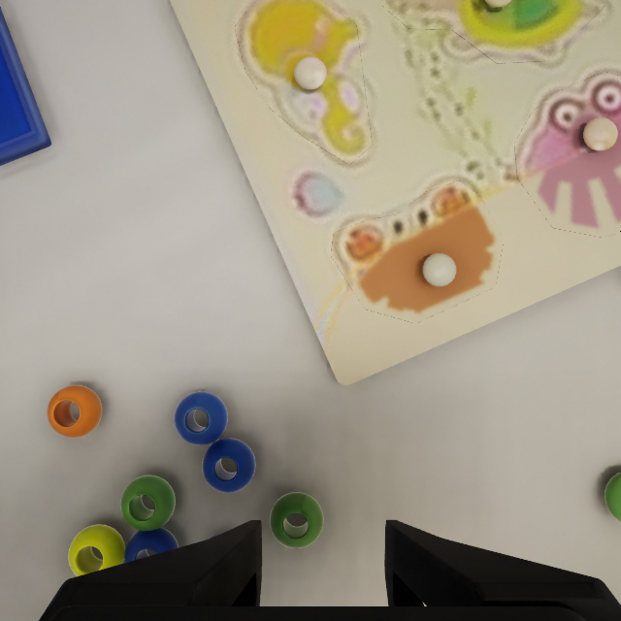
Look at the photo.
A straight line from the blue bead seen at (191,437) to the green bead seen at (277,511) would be 4.0 cm long.
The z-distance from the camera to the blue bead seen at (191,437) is 22.3 cm.
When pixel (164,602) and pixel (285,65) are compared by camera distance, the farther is pixel (285,65).
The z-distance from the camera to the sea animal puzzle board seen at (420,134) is 23.7 cm.
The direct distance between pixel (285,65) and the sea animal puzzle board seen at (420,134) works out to 5.7 cm.
